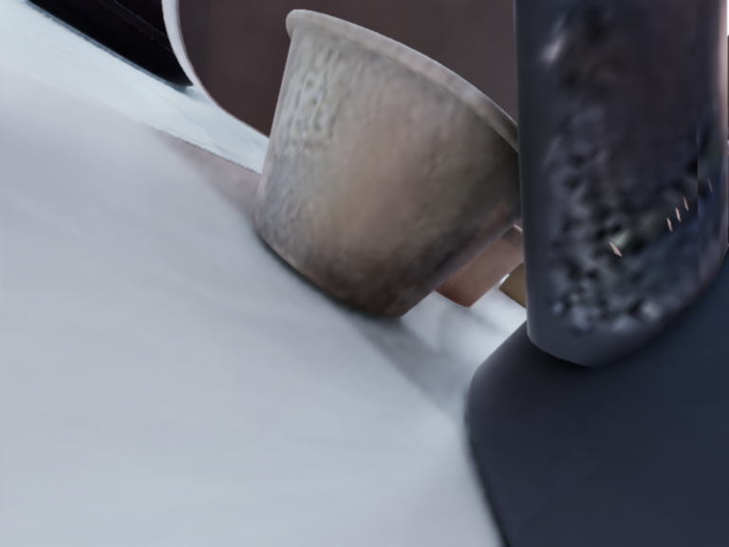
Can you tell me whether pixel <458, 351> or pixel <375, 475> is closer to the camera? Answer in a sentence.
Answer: Pixel <375, 475> is the nearer one.
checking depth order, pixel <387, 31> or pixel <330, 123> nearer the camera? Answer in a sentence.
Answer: Pixel <330, 123> is nearer.
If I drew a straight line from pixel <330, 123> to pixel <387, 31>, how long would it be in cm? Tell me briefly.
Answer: Close to 12.5 cm.
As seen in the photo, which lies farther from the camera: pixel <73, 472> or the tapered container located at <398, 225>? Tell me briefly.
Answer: Farther: the tapered container located at <398, 225>
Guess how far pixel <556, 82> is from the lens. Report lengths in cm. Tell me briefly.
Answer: Roughly 4.0 cm from the viewpoint.
